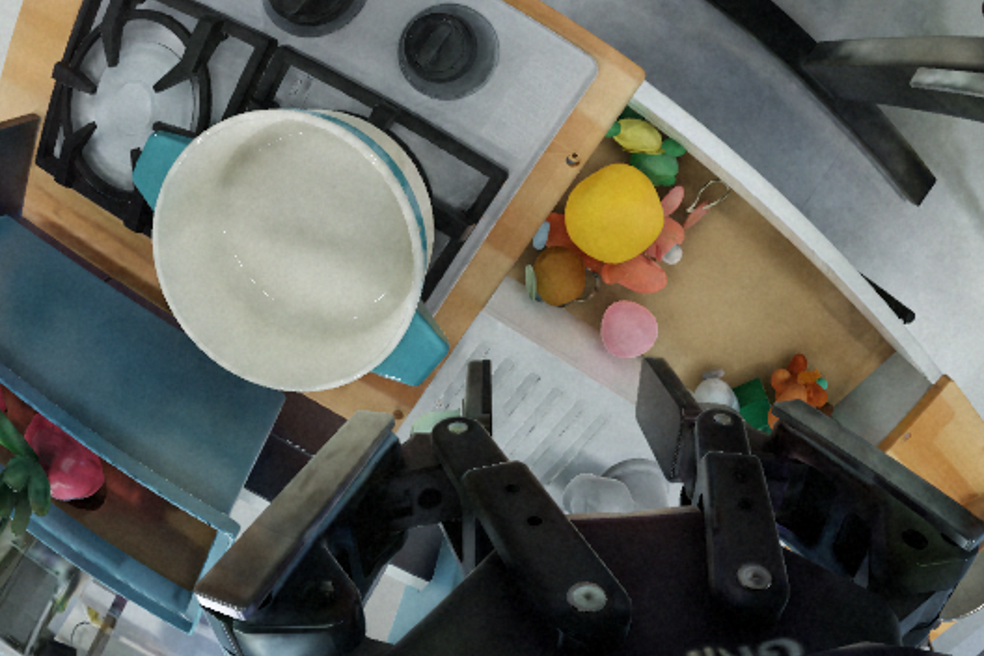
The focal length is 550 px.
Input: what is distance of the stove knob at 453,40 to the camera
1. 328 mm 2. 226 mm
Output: 2
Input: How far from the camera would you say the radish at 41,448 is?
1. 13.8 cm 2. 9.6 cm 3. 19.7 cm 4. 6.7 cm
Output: 3
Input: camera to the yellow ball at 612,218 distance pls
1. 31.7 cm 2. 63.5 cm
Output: 1
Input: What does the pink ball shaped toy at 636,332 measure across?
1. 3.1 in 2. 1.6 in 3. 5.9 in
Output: 2
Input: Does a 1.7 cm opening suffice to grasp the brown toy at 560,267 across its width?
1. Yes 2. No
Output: 2
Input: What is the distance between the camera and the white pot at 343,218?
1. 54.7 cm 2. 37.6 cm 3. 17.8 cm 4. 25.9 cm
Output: 4
